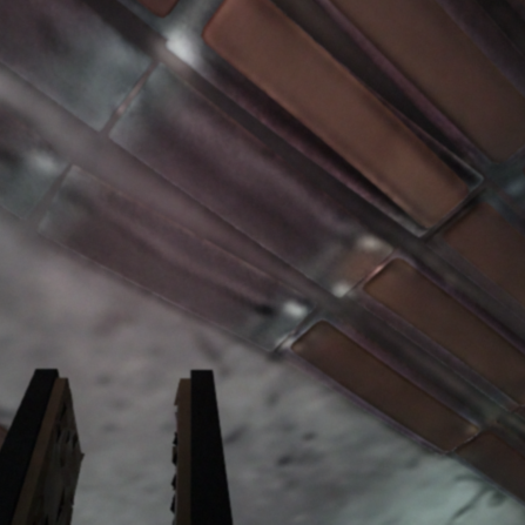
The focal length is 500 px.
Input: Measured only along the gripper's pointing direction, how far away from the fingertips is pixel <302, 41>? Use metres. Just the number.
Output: 0.029
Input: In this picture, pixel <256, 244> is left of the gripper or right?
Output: right
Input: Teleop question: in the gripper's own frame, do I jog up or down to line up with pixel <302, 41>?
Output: up
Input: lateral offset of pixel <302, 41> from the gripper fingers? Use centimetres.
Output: 3.2 to the right
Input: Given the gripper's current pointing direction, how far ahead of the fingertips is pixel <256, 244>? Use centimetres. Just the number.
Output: 3.1
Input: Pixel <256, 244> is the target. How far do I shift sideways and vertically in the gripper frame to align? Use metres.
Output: 0.027 to the right, 0.022 up
